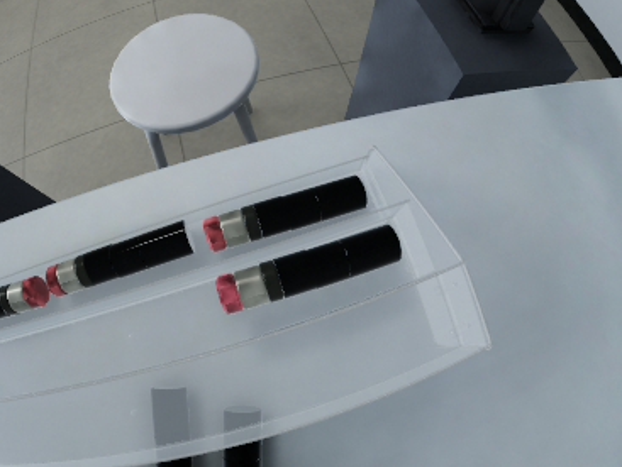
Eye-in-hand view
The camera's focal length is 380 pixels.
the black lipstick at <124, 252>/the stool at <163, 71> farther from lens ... The stool
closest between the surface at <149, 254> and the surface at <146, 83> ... The surface at <149, 254>
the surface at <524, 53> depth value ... 25.6 centimeters
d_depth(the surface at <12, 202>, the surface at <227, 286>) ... 23.5 centimeters
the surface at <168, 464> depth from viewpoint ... 14.5 centimeters
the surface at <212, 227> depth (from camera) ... 17.3 centimeters
